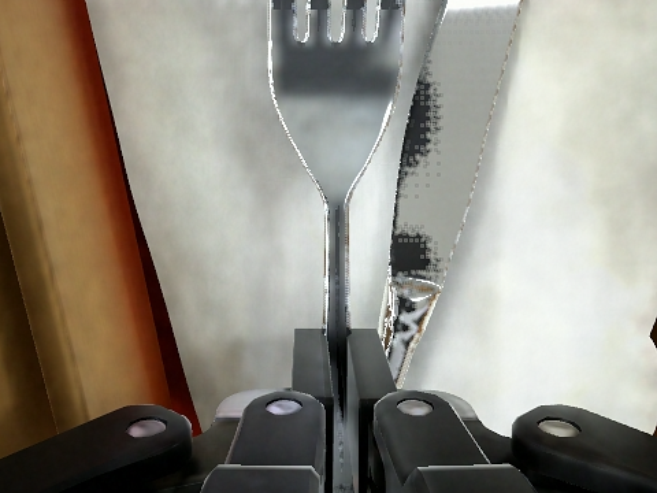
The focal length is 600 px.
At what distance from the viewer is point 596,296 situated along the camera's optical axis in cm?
15.8

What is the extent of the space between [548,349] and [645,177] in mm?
50

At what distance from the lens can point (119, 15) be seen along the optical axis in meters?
0.14

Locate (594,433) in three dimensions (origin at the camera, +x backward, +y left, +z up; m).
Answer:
(-0.079, -0.035, -0.024)

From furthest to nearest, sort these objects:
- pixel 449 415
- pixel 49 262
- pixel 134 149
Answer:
1. pixel 134 149
2. pixel 49 262
3. pixel 449 415

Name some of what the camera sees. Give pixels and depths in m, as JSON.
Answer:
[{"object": "silver knife", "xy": [461, 86], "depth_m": 0.145}]

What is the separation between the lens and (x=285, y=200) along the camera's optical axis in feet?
0.50

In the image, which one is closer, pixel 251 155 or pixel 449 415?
pixel 449 415

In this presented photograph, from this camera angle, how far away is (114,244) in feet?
0.46

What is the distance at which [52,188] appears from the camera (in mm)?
111

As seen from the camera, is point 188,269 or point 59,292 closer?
point 59,292

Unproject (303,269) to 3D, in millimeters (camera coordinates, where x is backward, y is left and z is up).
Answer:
(-157, 7, -6)

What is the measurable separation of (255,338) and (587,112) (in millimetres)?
101

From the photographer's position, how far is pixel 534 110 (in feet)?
0.49

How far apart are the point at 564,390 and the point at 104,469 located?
132mm

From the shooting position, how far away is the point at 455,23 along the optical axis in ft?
0.47

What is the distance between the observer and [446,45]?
0.14m

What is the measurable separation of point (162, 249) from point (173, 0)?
0.06 meters
